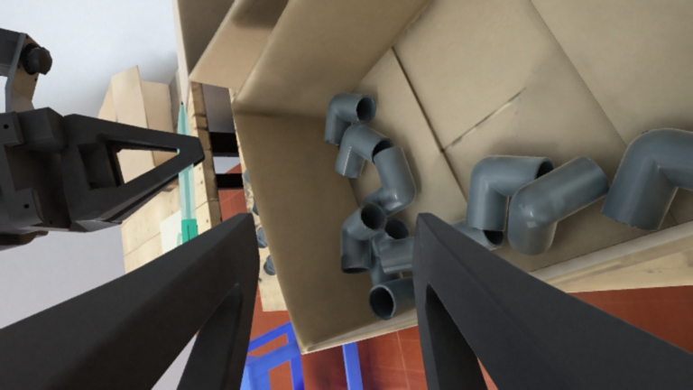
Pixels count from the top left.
Quick one: depth of the gray elbow near x=399, y=177?
a. 12 inches
b. 26 inches
a
What's the distance from my viewpoint to the gray plastic pipe fitting near x=668, y=151?
a. 14 inches
b. 7 inches
b
Q: distance between the gray plastic pipe fitting near x=668, y=151 and pixel x=291, y=96?
a. 11 inches
b. 42 inches
c. 26 inches
d. 17 inches
a
distance camera pixel x=480, y=316
a. 3 inches
b. 4 inches
c. 1 inch
d. 2 inches
d
Tell me how far into the scene pixel x=291, y=96 sits, measured from the camera.
a. 14 inches
b. 31 inches
c. 21 inches
a
Distance of pixel x=543, y=3 from the lens?
a. 5 inches
b. 9 inches
b
Seen from the camera, which is farther off, pixel x=402, y=13 or pixel x=347, y=349?
a. pixel x=402, y=13
b. pixel x=347, y=349
b
